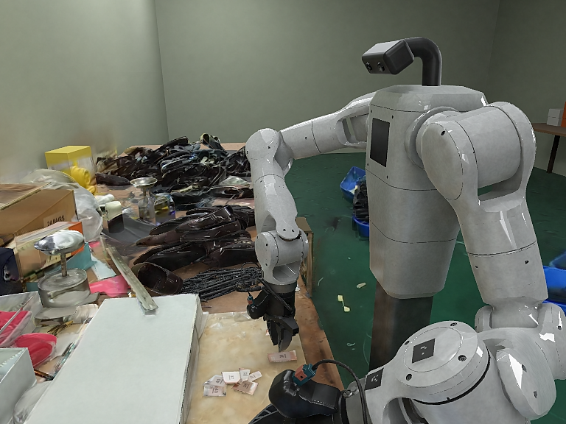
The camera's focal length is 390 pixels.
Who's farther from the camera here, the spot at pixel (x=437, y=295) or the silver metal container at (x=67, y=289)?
The spot at pixel (x=437, y=295).

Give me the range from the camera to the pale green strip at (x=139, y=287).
Approximately 1157 millimeters.

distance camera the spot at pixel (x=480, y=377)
Approximately 294 millimeters.

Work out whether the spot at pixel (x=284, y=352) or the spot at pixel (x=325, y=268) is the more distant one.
The spot at pixel (x=325, y=268).

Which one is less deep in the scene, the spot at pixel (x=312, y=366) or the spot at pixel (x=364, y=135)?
The spot at pixel (x=312, y=366).

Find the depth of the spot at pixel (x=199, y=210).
Approximately 1558 millimeters.

